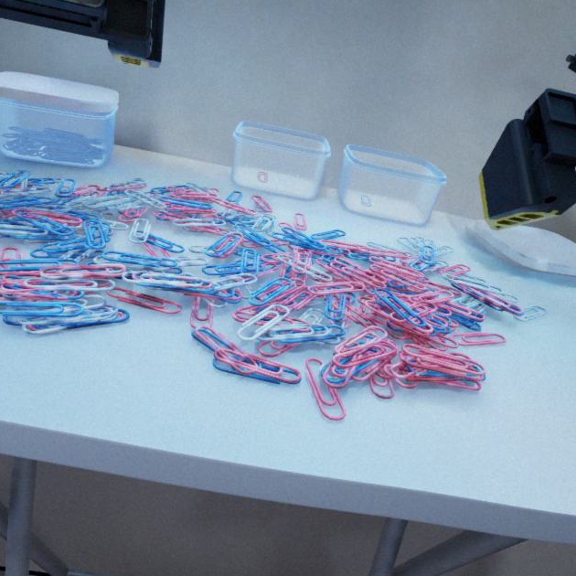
Depth of the clear container near <367, 176> from the viewer?
332mm

depth of the surface at <20, 222>
207mm

Please determine how far apart the surface at <48, 89> and the clear container near <367, 176> are.
225mm

Check whether the distance from the camera to the surface at <448, 561> is below 200mm.
No

How far away does the surface at <531, 307> sit from the point where this was shot?
254mm

Give me the range from the camera to the surface at <16, 496>.
405mm

Tell me how far it is between the surface at <531, 307> and the surface at <16, 496>.
443mm

